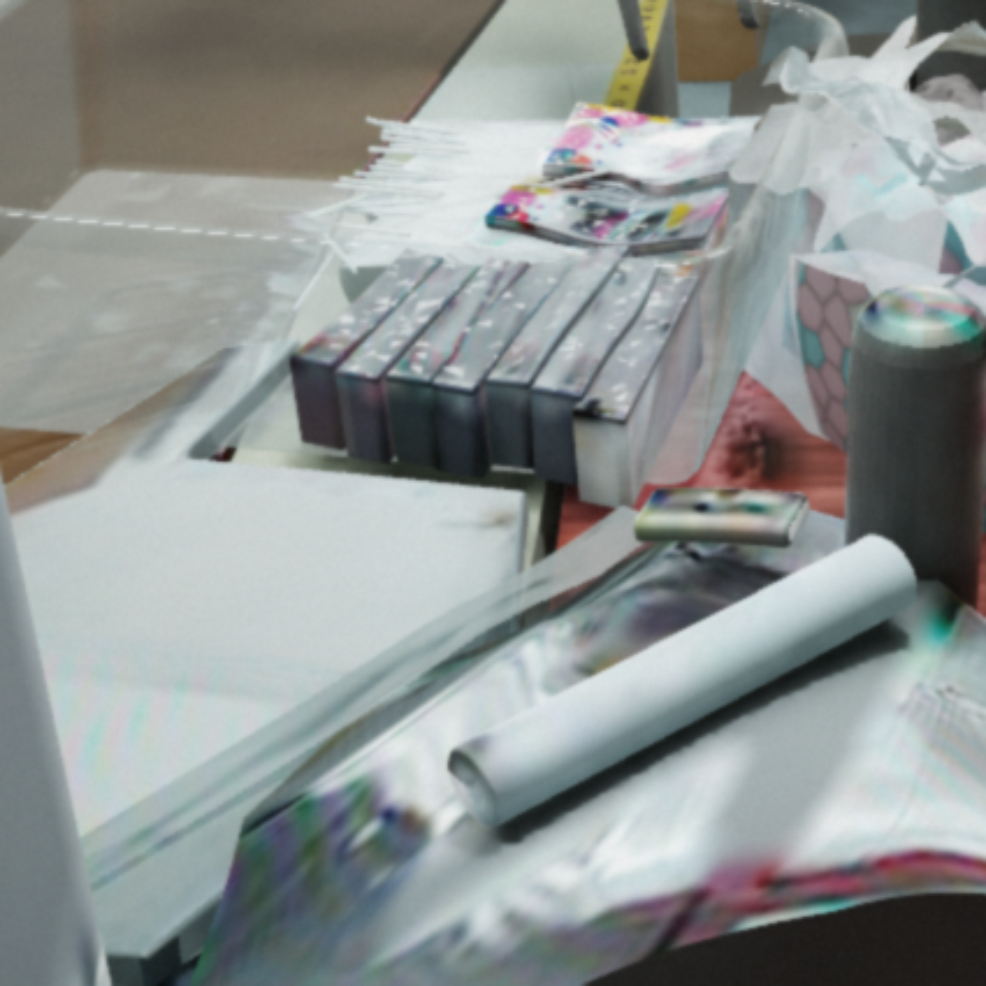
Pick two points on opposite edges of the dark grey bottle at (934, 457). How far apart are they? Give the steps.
Real span ≈ 6.4 cm
Endpoints: (847, 454), (985, 460)
Apparent span = √((985 − 847)² + (460 − 454)²) = 138 px
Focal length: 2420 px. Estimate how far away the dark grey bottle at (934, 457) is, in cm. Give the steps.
Distance from the camera = focal length × real span ÷ apparent span = 2420 × 6.4 ÷ 138 = 112.2 cm
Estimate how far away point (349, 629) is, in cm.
125.3
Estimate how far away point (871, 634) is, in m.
1.115
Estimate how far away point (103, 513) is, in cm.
138.1
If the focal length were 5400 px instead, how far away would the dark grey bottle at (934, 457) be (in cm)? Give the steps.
Distance from the camera = focal length × real span ÷ apparent span = 5400 × 6.4 ÷ 138 = 250.4 cm
